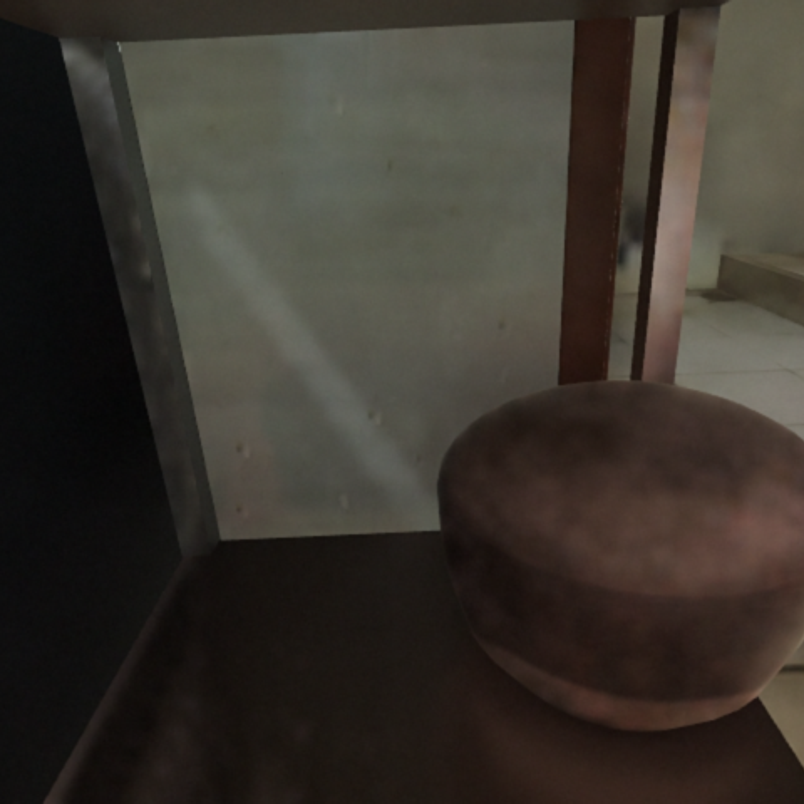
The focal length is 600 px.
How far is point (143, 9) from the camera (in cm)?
29.7
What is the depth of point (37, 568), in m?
0.463
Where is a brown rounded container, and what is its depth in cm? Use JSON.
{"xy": [712, 548], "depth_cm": 25.4}
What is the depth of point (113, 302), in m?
0.587
